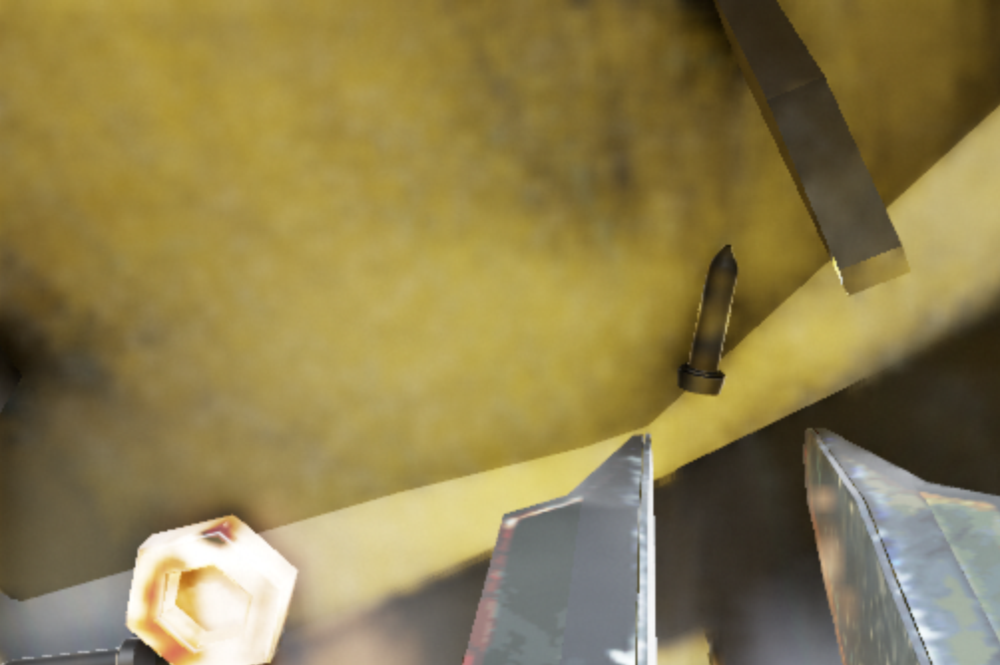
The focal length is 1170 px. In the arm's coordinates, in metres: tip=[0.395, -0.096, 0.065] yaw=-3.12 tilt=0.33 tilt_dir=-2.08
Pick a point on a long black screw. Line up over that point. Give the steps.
Long black screw: at (114, 664)
Spot straight below the gripper: (653, 418)
Offset right in the image ≈ -0.086 m
Offset up in the image ≈ -0.036 m
Image right, in the arm's axes = (cos(yaw), sin(yaw)) = (cos(-3.12), sin(-3.12)) = (-1.000, -0.022)
Image up, in the arm's axes = (-sin(yaw), cos(yaw)) = (0.022, -1.000)
Move = offset right × image right + offset up × image up = -0.086 × (-1.000, -0.022) + (-0.036) × (0.022, -1.000) = (0.085, 0.038) m
Goal = tip + move = (0.395, -0.096) + (0.085, 0.038) = (0.480, -0.058) m
Distance to move = √(0.085² + 0.038²) = 0.093 m
Lined up before moving (within 0.02 m)? 0.093 ≥ 0.02, so no
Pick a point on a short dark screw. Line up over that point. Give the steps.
Short dark screw: at (712, 321)
Spot straight below the gripper: (653, 418)
Offset right in the image ≈ 0.007 m
Offset up in the image ≈ 0.015 m
Image right, in the arm's axes = (cos(yaw), sin(yaw)) = (cos(-3.12), sin(-3.12)) = (-1.000, -0.022)
Image up, in the arm's axes = (-sin(yaw), cos(yaw)) = (0.022, -1.000)
Move = offset right × image right + offset up × image up = 0.007 × (-1.000, -0.022) + 0.015 × (0.022, -1.000) = (-0.007, -0.015) m
Goal = tip + move = (0.395, -0.096) + (-0.007, -0.015) = (0.388, -0.111) m
Distance to move = √((-0.007)² + (-0.015)²) = 0.017 m
Lined up before moving (within 0.02 m)? 0.017 < 0.02, so yes
